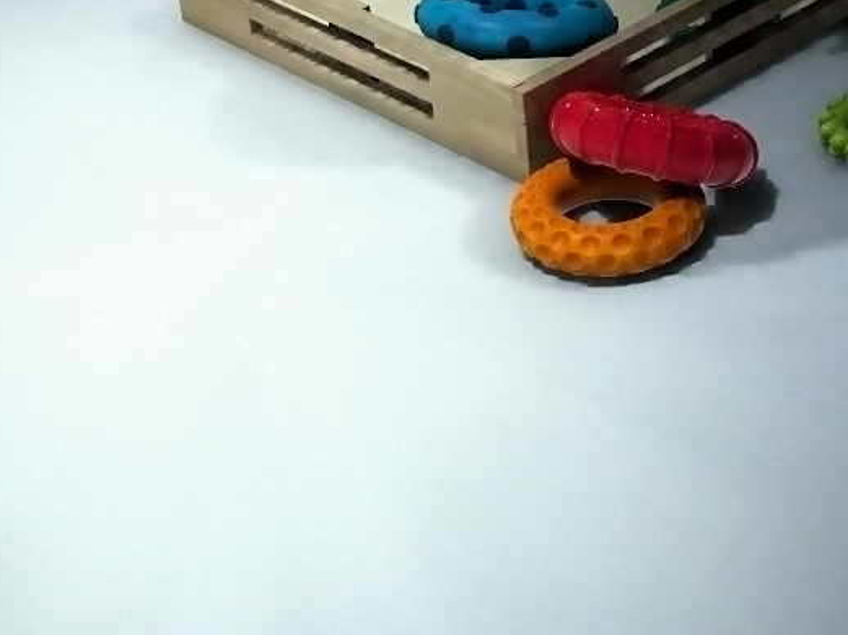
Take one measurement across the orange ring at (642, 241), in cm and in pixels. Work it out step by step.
Physical size ≈ 8.6 cm
Edges: (513, 201), (694, 242)
Size in the image = √((694 − 513)² + (242 − 201)²) = 186 px
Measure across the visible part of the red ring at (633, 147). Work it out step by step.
Physical size ≈ 9.5 cm
Edges: (550, 120), (758, 161)
Size in the image = √((758 − 550)² + (161 − 120)²) = 212 px
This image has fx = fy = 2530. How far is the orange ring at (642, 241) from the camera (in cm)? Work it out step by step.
Distance = focal length × physical size ÷ size in the image = 2530 × 8.6 ÷ 186 = 117.0 cm
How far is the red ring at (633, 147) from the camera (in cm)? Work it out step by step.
Distance = focal length × physical size ÷ size in the image = 2530 × 9.5 ÷ 212 = 113.4 cm
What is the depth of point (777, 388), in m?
1.036
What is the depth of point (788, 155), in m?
1.192
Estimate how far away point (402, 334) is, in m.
1.102
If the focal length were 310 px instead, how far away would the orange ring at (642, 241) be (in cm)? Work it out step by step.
Distance = focal length × physical size ÷ size in the image = 310 × 8.6 ÷ 186 = 14.3 cm
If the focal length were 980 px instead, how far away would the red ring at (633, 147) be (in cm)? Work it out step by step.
Distance = focal length × physical size ÷ size in the image = 980 × 9.5 ÷ 212 = 43.9 cm
